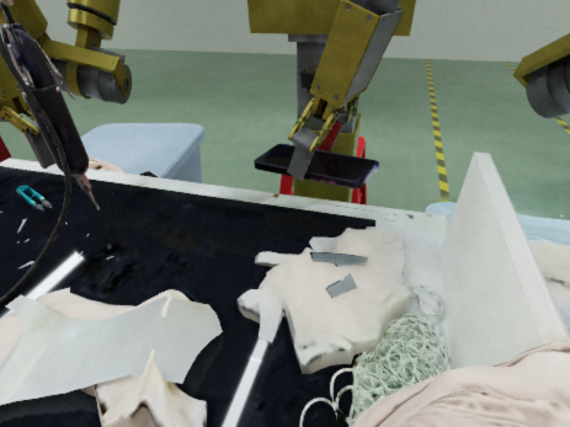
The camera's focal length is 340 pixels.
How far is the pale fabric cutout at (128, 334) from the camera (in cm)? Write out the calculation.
True span ~ 20.7 cm
Edges: (8, 353), (219, 321)
Span in pixels = sqrt((219 - 8)**2 + (353 - 321)**2) = 213 px
Depth = focal length * true span / span in pixels = 340 * 20.7 / 213 = 33.0 cm
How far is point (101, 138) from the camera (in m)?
1.16
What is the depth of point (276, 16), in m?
0.62
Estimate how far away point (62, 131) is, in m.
0.43
